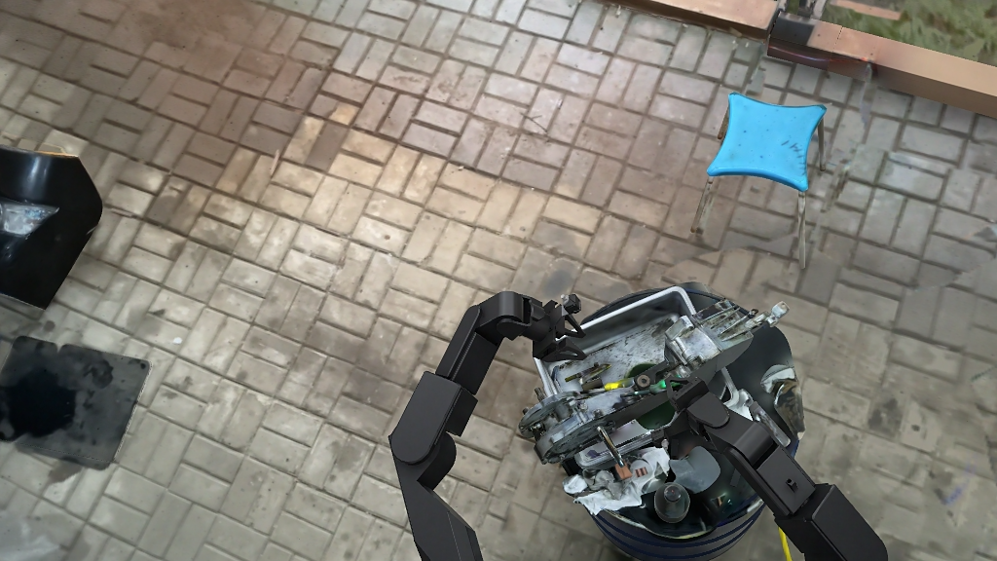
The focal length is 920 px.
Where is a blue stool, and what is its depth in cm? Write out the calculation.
Position in the image: (780, 130)
Endpoints: (713, 159), (807, 185)
Size in the image = √((807 − 713)² + (185 − 159)²) = 98 px
Physical size ≈ 28.1 cm
Distance = focal length × physical size / size in the image = 920 × 28.1 / 98 = 263.8 cm
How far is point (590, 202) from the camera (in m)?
3.21
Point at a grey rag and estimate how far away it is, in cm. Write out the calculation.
Position in the image: (700, 476)
Endpoints: (687, 454), (704, 489)
Size in the image = √((704 − 687)² + (489 − 454)²) = 39 px
Physical size ≈ 8.0 cm
Distance = focal length × physical size / size in the image = 920 × 8.0 / 39 = 188.7 cm
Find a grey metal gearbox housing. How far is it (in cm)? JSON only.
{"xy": [708, 326], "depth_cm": 183.6}
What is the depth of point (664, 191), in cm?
318.4
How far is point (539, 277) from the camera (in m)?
3.14
